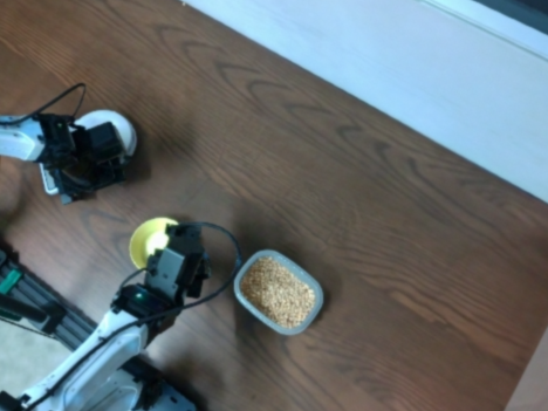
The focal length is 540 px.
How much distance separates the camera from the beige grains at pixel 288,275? approximately 1050 mm
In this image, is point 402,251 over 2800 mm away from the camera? no
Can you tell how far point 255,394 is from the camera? approximately 1016 mm
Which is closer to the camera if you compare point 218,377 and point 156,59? point 218,377
